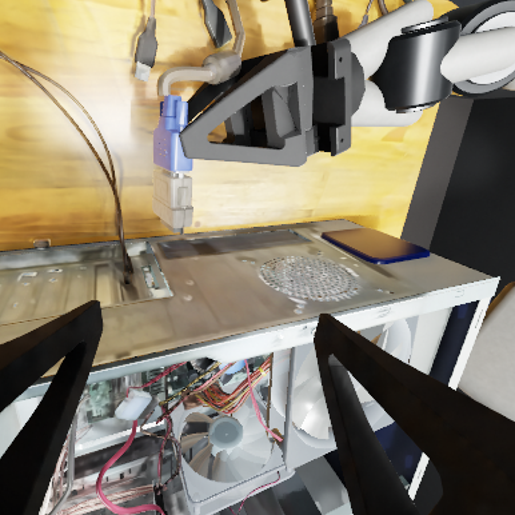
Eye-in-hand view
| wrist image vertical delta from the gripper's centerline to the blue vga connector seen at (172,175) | up: 0.032 m |
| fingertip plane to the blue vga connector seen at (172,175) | 0.091 m |
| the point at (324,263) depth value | 0.270 m |
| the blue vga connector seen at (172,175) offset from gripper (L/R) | left: 0.025 m |
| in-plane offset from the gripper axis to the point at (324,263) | right: 0.099 m and down: 0.063 m |
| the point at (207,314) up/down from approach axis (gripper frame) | down: 0.050 m |
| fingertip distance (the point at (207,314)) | 0.078 m |
